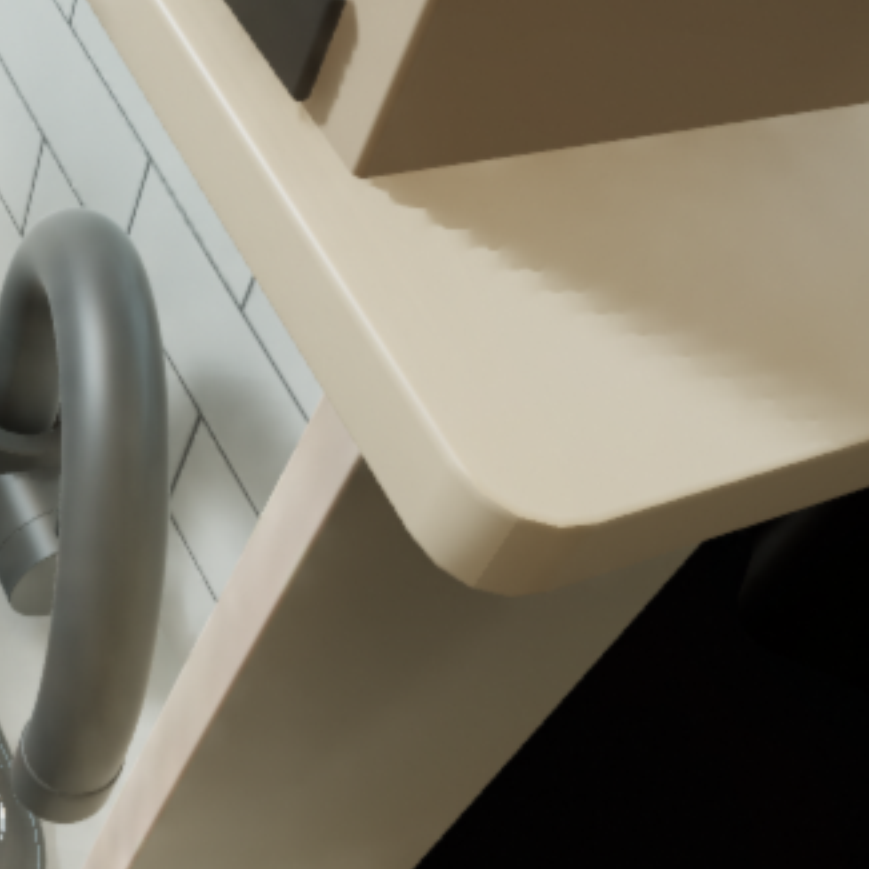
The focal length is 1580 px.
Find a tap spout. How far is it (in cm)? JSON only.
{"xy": [43, 331], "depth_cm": 35.9}
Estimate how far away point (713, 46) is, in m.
0.15
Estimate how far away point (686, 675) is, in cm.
118.9
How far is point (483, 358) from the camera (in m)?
0.13
